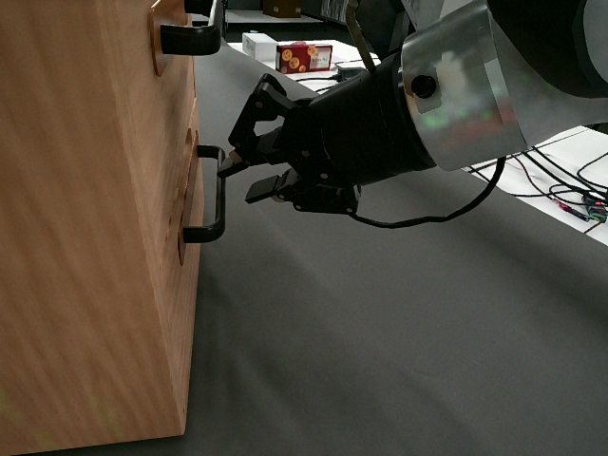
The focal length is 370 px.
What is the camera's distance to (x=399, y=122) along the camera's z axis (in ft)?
0.695

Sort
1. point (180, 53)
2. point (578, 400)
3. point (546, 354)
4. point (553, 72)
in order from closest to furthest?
point (553, 72) → point (180, 53) → point (578, 400) → point (546, 354)

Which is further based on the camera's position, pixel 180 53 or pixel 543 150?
pixel 543 150

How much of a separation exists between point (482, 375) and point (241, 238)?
328 millimetres

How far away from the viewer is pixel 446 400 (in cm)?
35.0

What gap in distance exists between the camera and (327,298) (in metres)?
0.437

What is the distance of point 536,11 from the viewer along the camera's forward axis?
111 millimetres

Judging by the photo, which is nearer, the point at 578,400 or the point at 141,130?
the point at 141,130

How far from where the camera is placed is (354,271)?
48.1 cm

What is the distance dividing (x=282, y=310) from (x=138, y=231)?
0.269 meters

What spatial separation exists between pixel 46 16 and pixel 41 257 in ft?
0.341

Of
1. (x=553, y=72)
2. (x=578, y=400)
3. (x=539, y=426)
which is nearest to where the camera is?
(x=553, y=72)

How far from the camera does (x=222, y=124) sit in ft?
2.688

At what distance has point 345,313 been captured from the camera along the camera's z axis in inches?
16.60

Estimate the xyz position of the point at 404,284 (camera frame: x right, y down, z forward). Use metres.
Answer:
(0.128, 0.072, 0.471)

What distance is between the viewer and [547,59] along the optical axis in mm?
130

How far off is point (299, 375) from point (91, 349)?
19.9cm

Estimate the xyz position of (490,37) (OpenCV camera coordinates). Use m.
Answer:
(0.088, -0.090, 0.173)

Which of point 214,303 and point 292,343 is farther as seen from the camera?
point 214,303

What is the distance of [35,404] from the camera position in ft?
0.767

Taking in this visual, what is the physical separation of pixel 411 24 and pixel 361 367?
0.304 meters

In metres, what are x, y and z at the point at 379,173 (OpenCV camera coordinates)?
(0.051, -0.037, 0.248)

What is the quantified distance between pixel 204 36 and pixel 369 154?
11.8 cm
